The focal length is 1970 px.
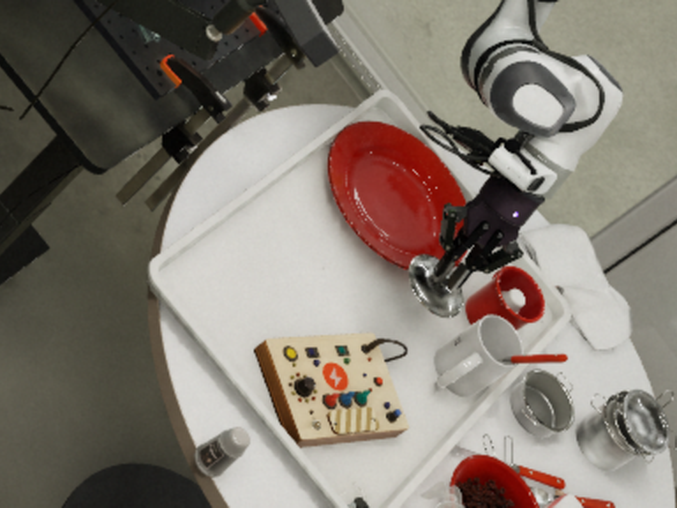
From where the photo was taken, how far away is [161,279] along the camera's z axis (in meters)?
2.53

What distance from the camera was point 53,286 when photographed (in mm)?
3406

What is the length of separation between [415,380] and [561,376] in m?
0.30

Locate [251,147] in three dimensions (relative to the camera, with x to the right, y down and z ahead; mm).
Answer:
(-122, -150, 2764)

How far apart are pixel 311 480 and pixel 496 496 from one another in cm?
30.5

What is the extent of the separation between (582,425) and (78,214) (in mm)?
1096

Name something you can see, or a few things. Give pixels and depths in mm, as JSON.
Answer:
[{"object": "grey container", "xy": [217, 463], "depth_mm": 2400}, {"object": "white mug", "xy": [466, 369], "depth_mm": 2683}, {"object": "white towel", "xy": [575, 274], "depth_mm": 3045}, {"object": "red bowl", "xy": [512, 480], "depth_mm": 2677}, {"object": "wooden switch board", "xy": [316, 374], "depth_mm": 2570}]

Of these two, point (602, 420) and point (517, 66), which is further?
point (602, 420)

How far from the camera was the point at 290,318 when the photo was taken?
8.643 feet

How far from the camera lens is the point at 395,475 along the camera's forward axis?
261.0cm

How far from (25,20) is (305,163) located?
55.1cm

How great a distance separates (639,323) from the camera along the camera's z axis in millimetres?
4035

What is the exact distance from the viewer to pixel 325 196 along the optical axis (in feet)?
9.19

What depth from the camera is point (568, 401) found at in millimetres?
2853

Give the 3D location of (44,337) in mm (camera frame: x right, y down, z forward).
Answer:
(-498, 142, 3338)

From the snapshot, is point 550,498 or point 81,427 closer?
point 550,498

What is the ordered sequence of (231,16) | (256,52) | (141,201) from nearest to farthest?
(231,16) < (256,52) < (141,201)

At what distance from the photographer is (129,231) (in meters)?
3.58
